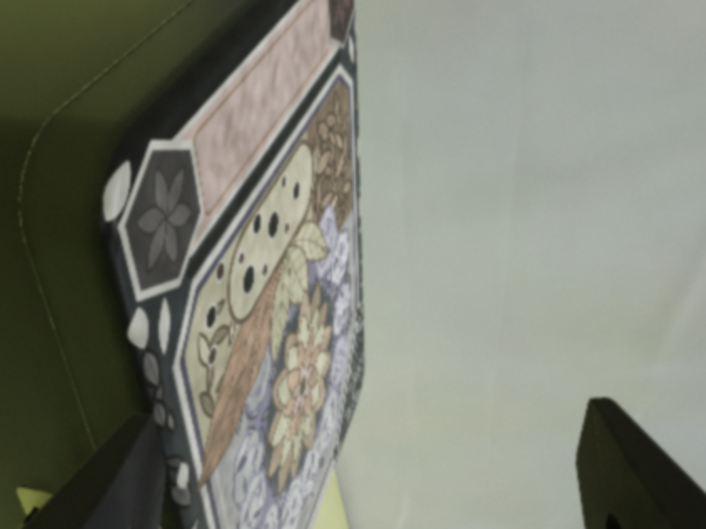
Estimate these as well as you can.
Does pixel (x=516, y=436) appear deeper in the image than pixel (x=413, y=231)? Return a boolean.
true
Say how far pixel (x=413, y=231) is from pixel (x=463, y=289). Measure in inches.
2.0
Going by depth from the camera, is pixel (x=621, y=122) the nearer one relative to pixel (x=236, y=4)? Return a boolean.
false
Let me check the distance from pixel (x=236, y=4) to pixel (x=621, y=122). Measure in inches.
8.3
